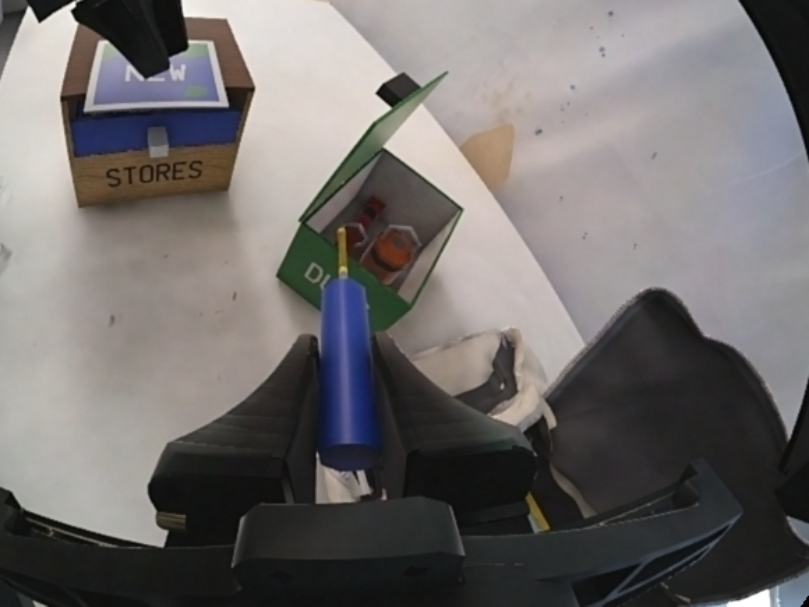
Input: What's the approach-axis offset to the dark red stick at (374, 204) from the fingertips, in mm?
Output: 354 mm.
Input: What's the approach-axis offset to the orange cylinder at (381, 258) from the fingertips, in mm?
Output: 264 mm.
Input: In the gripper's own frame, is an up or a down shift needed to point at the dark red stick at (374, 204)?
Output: Down.
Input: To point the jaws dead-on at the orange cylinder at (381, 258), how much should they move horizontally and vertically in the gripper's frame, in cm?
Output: 4.2 cm right and 5.9 cm down.
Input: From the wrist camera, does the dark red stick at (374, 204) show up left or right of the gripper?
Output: Right.
